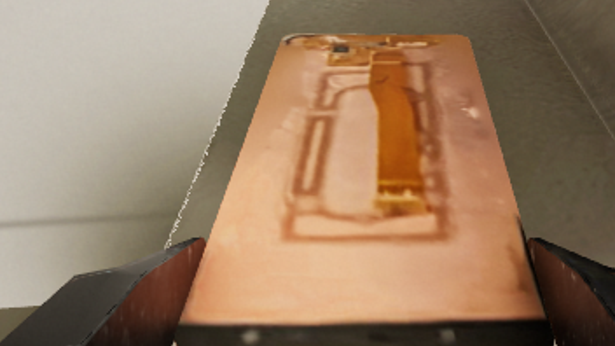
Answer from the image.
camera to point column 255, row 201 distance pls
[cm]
14.9 cm, roughly.

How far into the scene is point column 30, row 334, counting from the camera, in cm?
It's 8.7 cm away.

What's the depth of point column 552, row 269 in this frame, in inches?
Estimated at 4.3 in.

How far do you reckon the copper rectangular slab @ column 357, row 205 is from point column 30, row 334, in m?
roughly 0.078 m

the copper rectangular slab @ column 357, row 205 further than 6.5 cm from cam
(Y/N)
Y

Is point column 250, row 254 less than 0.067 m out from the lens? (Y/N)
N

